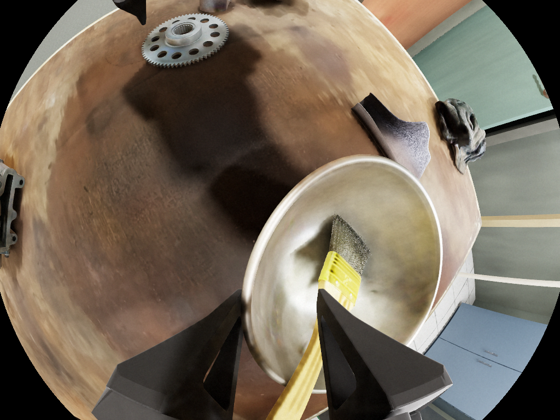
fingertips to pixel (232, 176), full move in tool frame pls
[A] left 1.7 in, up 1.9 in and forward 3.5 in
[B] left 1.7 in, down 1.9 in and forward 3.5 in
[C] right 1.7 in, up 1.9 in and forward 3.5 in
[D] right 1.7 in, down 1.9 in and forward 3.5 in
A
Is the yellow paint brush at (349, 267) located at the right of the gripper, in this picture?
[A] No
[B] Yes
B
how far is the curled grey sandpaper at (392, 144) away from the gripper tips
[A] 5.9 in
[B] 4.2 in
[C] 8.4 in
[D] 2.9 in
C
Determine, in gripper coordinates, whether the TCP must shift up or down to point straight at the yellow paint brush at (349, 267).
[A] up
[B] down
B
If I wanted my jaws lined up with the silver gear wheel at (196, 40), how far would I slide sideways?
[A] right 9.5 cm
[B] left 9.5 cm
B
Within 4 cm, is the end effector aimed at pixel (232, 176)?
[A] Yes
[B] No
B
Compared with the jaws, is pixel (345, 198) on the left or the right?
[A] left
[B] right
B
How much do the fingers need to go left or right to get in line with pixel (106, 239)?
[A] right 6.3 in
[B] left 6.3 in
B
